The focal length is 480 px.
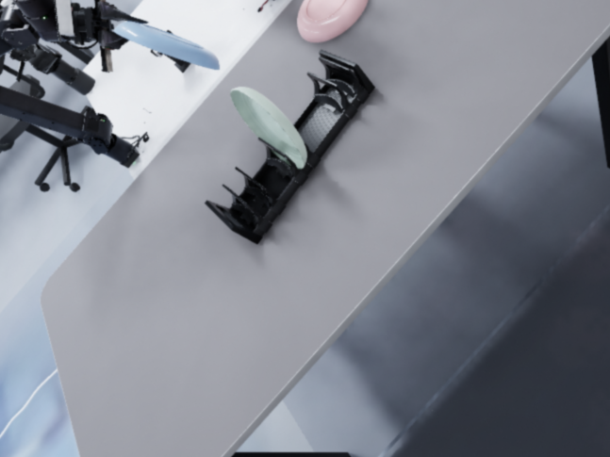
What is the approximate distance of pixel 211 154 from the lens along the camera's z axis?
46.32 inches

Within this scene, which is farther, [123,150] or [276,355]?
[123,150]

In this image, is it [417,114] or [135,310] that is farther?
[135,310]

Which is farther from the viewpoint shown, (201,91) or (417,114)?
(201,91)

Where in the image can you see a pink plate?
[315,12]

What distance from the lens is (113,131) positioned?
4.844 ft

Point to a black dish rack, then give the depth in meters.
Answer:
(334, 99), 0.971 meters

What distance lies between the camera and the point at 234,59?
1.272 metres

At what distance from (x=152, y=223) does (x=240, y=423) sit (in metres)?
0.562

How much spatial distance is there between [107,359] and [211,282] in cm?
30.8

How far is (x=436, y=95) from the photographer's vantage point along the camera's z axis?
0.862 meters

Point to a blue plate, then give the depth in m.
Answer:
[163, 44], 0.847 m

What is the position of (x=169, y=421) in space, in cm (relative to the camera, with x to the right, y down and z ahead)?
(-25.0, 35.8, 93.4)

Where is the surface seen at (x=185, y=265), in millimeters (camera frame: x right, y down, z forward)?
(-259, 79, 1076)

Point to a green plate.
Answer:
[276, 134]

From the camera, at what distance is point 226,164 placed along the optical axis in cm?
112.9

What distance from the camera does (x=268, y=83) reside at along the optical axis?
1159mm

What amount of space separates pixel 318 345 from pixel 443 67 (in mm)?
558

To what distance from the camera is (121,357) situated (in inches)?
42.45

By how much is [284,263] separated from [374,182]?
0.753 ft

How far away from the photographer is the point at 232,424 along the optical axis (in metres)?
0.850
